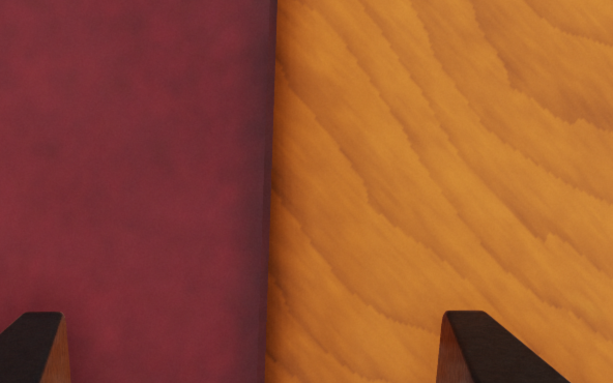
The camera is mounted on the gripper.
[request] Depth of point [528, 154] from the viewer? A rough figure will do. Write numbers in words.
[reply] seventeen centimetres
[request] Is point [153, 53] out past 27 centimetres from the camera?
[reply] no
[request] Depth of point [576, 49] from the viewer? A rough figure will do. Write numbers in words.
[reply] seventeen centimetres
